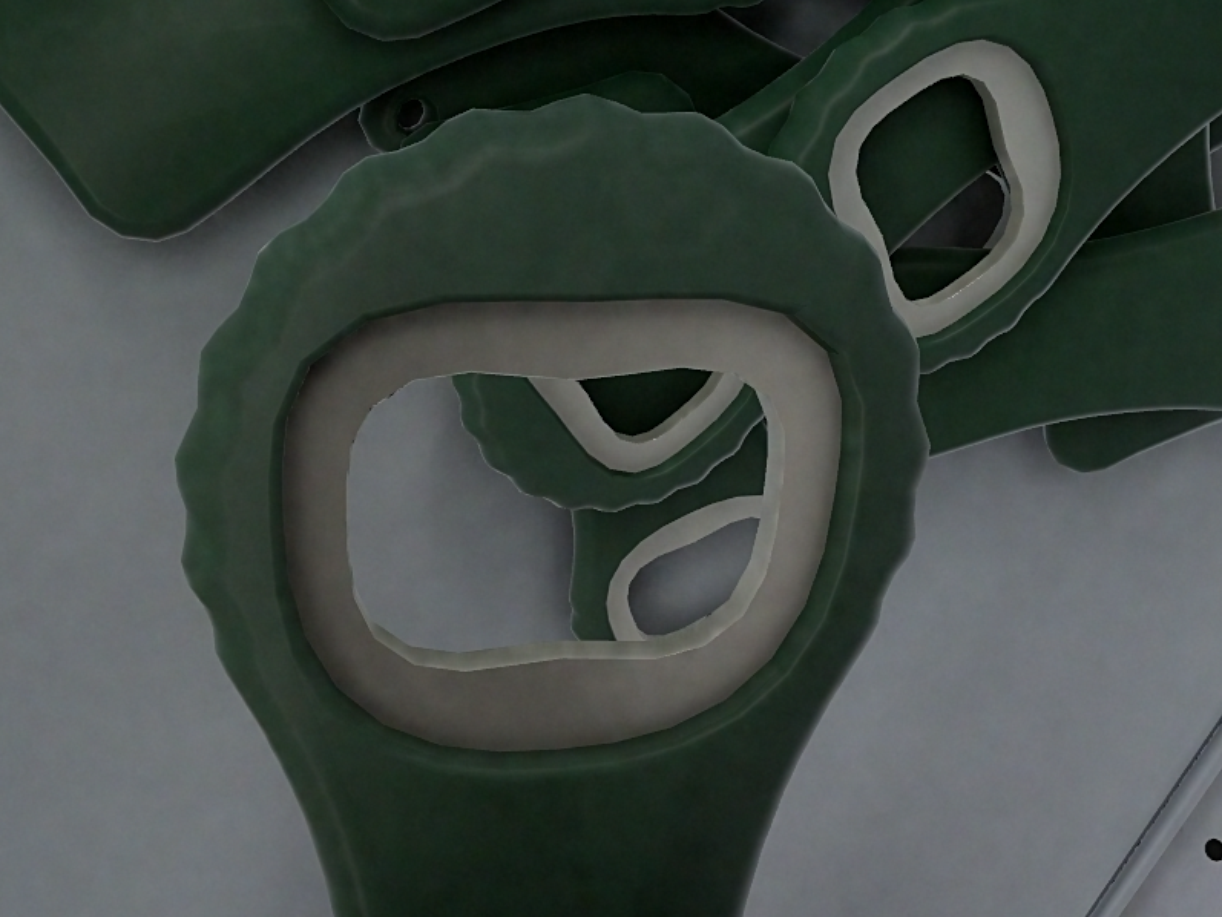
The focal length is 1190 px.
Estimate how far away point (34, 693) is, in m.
0.173
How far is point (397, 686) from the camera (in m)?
0.074
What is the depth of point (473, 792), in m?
0.075
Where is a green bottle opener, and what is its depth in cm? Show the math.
Pixel: (557, 831)
Endpoints: (187, 582), (890, 582)
Apparent size = 890 - 187 = 703 px
Physical size ≈ 4.3 cm
Distance = focal length * physical size / apparent size = 1190 * 4.3 / 703 = 7.3 cm
